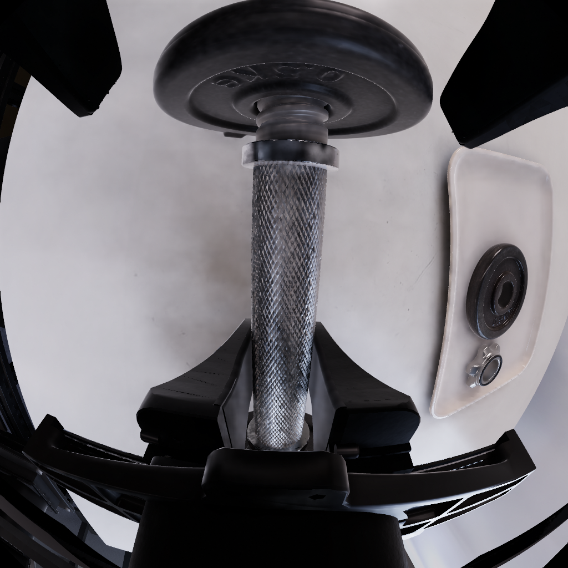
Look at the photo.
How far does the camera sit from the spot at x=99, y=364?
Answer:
16.4 centimeters.
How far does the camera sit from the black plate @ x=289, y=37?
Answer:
3.5 centimeters.
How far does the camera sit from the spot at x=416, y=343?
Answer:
20.1 centimeters.
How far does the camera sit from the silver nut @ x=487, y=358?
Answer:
20.3 centimeters.
